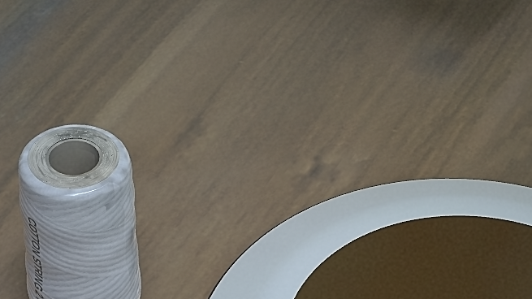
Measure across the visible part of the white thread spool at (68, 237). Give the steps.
Physical span ≈ 4.9 cm
Endpoints: (24, 241), (135, 233)
Apparent span = √((135 - 24)² + (241 - 233)²) = 111 px
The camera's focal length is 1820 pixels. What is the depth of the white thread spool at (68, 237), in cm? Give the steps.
Distance from the camera = focal length · physical span / apparent span = 1820 · 4.9 / 111 = 80.3 cm
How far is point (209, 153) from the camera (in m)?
0.936
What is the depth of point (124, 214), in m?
0.791
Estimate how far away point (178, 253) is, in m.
0.886
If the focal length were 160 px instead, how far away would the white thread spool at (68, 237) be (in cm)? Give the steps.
Distance from the camera = focal length · physical span / apparent span = 160 · 4.9 / 111 = 7.1 cm
